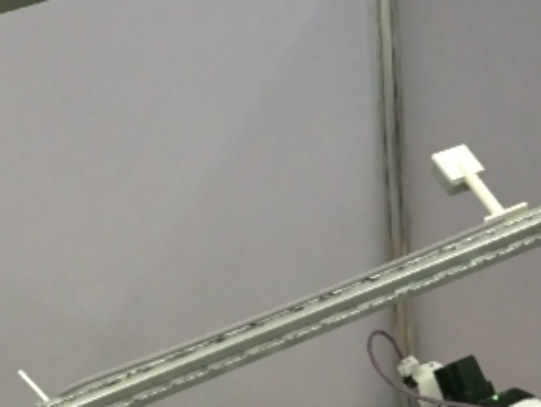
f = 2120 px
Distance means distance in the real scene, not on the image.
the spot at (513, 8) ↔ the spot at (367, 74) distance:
36cm
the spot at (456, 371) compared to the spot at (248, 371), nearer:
the spot at (456, 371)
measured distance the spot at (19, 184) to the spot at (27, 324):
23cm
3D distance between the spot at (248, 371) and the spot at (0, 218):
59cm
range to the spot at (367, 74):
348cm
